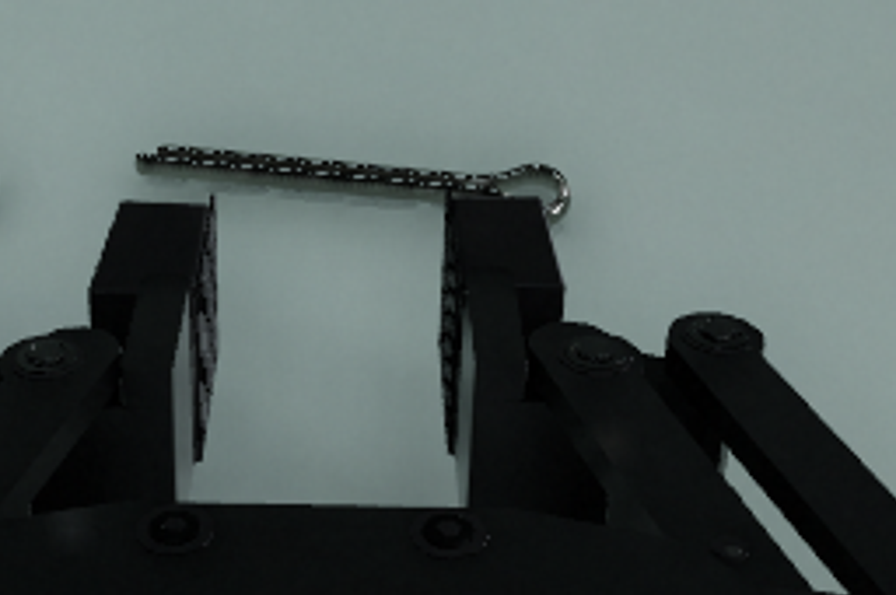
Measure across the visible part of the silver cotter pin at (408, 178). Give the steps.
Physical size ~ 5.0 cm
Endpoints: (157, 147), (570, 198)
Size in the image = sqrt((570 - 157)**2 + (198 - 147)**2) = 416 px
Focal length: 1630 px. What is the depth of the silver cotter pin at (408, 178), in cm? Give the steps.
Depth = focal length * physical size / size in the image = 1630 * 5.0 / 416 = 19.6 cm
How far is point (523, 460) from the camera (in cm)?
12.5
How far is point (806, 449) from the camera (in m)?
0.11
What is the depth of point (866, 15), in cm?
21.6
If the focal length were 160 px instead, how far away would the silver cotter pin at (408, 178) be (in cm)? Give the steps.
Depth = focal length * physical size / size in the image = 160 * 5.0 / 416 = 1.9 cm
